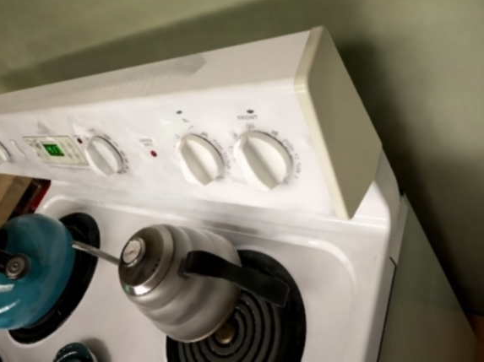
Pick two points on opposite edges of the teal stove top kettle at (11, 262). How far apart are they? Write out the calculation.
Real span ~ 17.5 cm
Opposite edges: (3, 223), (25, 326)
Apparent span = sqrt((25 - 3)**2 + (326 - 223)**2) = 105 px
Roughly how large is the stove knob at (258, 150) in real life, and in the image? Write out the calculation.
Real span ~ 5.2 cm
Opposite edges: (248, 131), (277, 185)
Apparent span = sqrt((277 - 248)**2 + (185 - 131)**2) = 61 px
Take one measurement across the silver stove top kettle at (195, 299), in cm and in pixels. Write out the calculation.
Real span ~ 13.0 cm
Opposite edges: (168, 335), (234, 248)
Apparent span = sqrt((234 - 168)**2 + (335 - 248)**2) = 109 px
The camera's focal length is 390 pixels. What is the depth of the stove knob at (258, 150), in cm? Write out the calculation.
Depth = focal length * real span / apparent span = 390 * 5.2 / 61 = 33.2 cm
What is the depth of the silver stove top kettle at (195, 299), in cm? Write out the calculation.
Depth = focal length * real span / apparent span = 390 * 13.0 / 109 = 46.5 cm
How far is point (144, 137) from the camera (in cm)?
41.4
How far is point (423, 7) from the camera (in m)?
0.329
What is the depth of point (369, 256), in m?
0.412
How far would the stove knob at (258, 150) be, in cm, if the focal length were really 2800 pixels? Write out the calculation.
Depth = focal length * real span / apparent span = 2800 * 5.2 / 61 = 238.7 cm
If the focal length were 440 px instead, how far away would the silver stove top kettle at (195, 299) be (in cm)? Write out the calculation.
Depth = focal length * real span / apparent span = 440 * 13.0 / 109 = 52.5 cm
